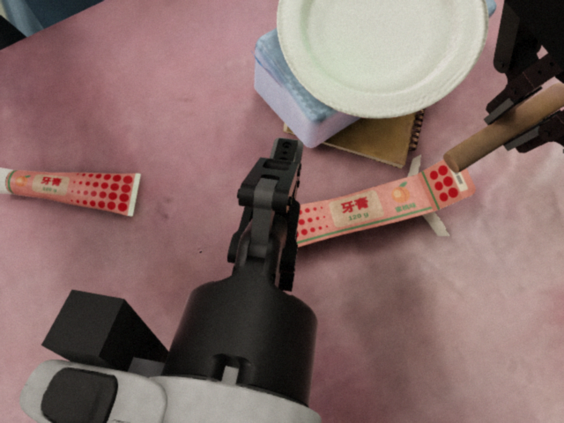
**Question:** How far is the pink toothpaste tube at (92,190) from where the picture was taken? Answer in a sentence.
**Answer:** The camera is 0.413 m from the pink toothpaste tube at (92,190).

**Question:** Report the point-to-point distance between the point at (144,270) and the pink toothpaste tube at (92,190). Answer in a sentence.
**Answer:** It's about 0.109 m.

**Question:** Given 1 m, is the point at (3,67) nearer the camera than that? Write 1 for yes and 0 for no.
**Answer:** 1

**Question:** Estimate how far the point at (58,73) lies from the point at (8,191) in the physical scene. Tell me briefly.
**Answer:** Straight line: 0.161 m.

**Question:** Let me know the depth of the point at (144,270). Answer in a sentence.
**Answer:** That's 0.411 m.

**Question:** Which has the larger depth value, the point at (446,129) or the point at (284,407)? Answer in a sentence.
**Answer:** The point at (446,129) is deeper.

